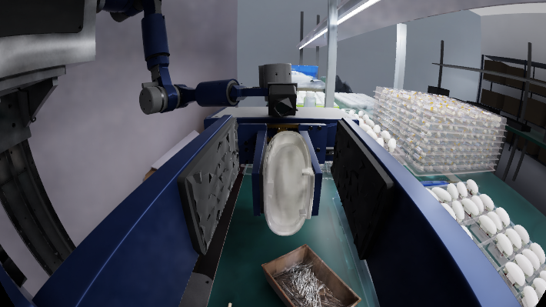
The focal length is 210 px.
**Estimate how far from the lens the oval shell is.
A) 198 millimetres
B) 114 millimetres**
B

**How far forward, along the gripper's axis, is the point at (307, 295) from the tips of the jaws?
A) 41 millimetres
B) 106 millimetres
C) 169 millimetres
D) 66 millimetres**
D

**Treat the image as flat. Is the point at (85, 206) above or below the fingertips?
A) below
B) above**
A

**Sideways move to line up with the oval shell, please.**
4 millimetres to the right

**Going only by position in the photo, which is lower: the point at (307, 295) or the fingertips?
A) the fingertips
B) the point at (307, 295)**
B

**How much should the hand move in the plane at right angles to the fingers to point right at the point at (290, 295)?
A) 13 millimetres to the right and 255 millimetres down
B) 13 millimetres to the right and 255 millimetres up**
A

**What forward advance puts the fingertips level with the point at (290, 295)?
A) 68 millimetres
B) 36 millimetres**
A

